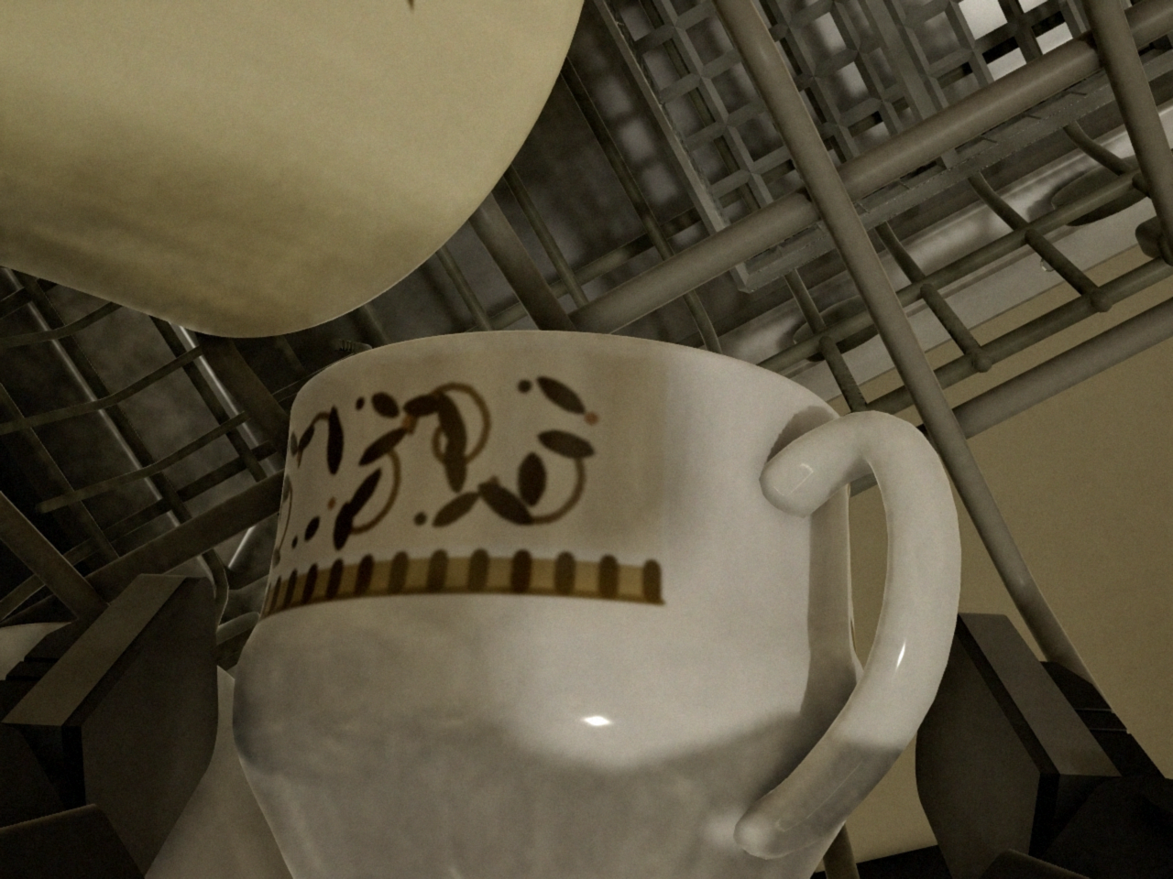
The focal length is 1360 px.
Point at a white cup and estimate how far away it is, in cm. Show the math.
Location: (574, 549)
Opposite edges: (262, 604), (958, 604)
Apparent span = 958 - 262 = 696 px
Real span ~ 6.6 cm
Distance from the camera = focal length * real span / apparent span = 1360 * 6.6 / 696 = 12.9 cm
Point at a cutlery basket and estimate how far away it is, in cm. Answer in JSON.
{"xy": [887, 22], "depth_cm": 35.5}
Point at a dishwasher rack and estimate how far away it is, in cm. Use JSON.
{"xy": [1134, 30], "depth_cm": 15.6}
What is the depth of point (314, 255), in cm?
13.2
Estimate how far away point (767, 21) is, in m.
0.50
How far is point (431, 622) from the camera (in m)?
0.12
